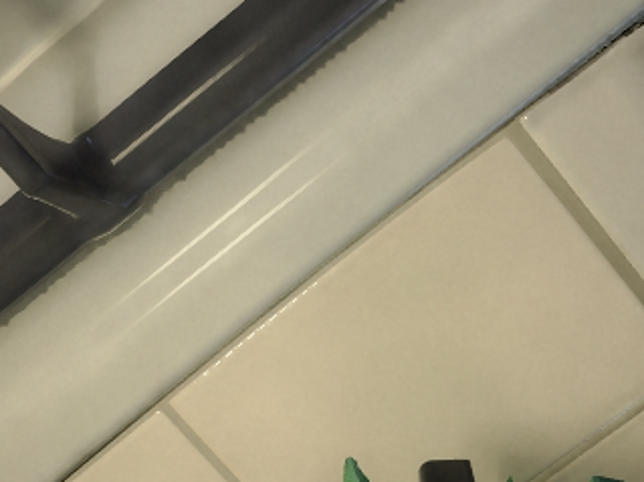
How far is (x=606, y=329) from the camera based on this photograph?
0.957 feet

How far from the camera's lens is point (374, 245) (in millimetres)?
289

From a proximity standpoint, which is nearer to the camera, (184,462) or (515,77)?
(515,77)

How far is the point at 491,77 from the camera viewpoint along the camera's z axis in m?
0.278

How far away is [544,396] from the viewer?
0.970 ft

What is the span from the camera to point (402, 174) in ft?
0.933

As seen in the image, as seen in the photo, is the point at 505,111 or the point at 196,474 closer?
the point at 505,111

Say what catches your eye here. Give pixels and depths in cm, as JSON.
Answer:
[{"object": "burner grate", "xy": [277, 21], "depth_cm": 27.2}]

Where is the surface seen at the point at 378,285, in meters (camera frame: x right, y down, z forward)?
(0.014, 0.011, 0.291)

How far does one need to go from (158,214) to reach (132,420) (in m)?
0.054

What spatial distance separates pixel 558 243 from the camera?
0.287 m

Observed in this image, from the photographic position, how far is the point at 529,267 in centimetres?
28.9

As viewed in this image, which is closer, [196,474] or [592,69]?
[592,69]

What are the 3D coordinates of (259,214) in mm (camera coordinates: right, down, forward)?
(-15, -6, 290)

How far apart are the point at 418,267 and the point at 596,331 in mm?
48

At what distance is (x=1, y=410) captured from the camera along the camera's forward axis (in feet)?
1.010

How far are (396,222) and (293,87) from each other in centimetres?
4.2

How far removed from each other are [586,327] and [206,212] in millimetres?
100
